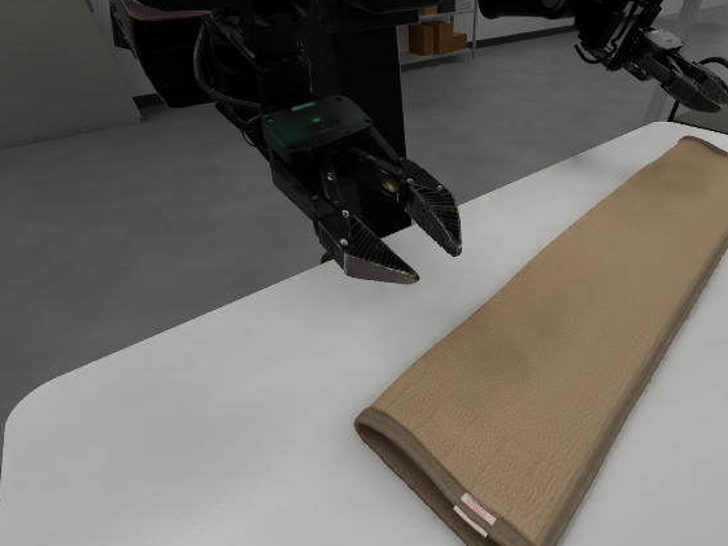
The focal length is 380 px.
Operator: Is the camera closer to pixel (707, 167) than to the brown towel near (530, 415)? Reply YES or NO.
Robot: NO
Operator: Is pixel (674, 464) nearer to the camera than pixel (388, 320), or the other way round?
Robot: I'd say pixel (674, 464).
Operator: So how far away from us is pixel (133, 310) in this picture? Use mm.
Robot: Maybe 1786 mm.
Operator: how far the brown towel near (530, 415) from pixel (707, 167)
Use mm.
Robot: The distance is about 615 mm.
Operator: How far off is pixel (149, 39) from whoever took this picture? Use mm.
Robot: Close to 369 mm.
Operator: How far from pixel (133, 310) is pixel (388, 320)? Use mm.
Robot: ~1652 mm
Operator: What is the depth value of pixel (182, 300)? Use mm.
Robot: 1797 mm from the camera.
